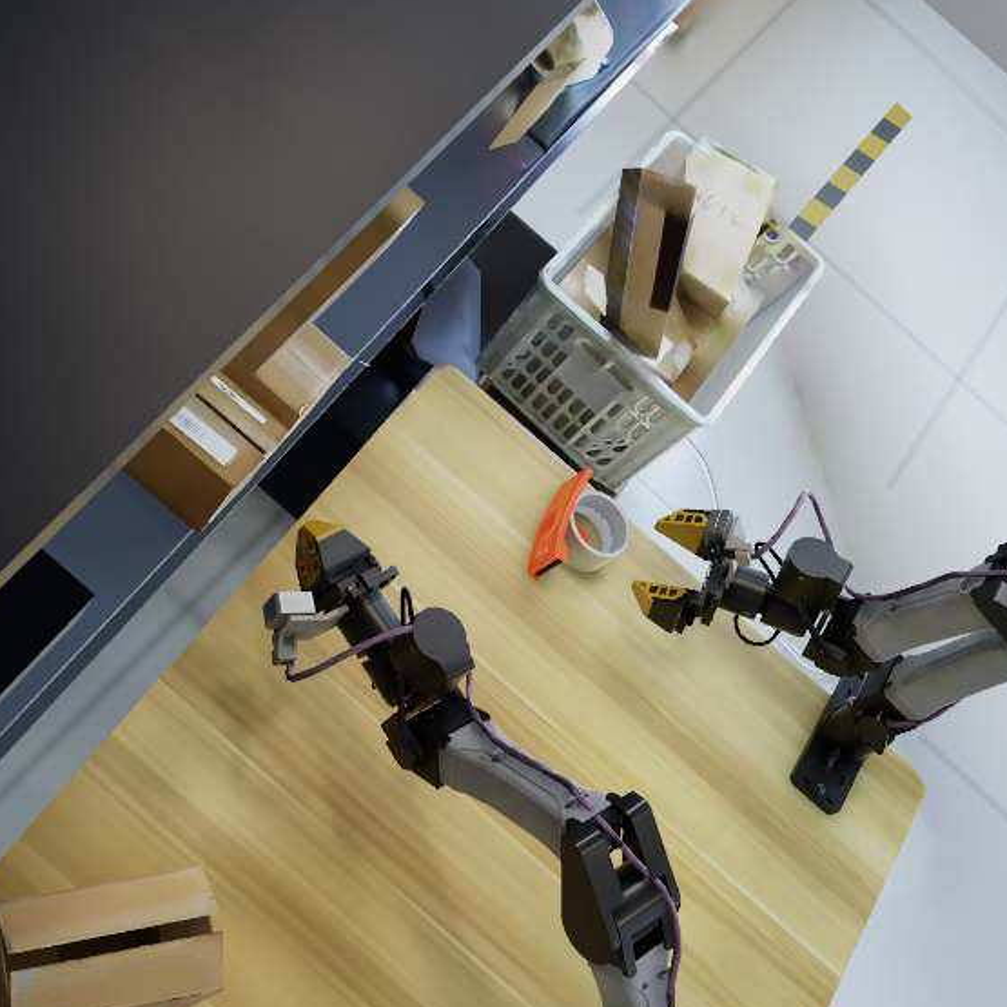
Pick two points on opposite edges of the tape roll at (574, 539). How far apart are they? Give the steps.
Real size ≈ 9.7 cm
Edge pixels: (551, 501), (593, 571)
Size in pixels = √((593 - 551)² + (571 - 501)²) = 82 px
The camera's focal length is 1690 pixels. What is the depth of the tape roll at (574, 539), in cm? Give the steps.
Distance = focal length · real size / size in pixels = 1690 · 9.7 / 82 = 199.9 cm
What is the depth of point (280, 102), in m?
0.89
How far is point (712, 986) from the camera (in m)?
1.83
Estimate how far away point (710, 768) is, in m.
1.96
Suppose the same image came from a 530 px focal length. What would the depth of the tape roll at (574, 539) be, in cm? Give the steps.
Distance = focal length · real size / size in pixels = 530 · 9.7 / 82 = 62.7 cm
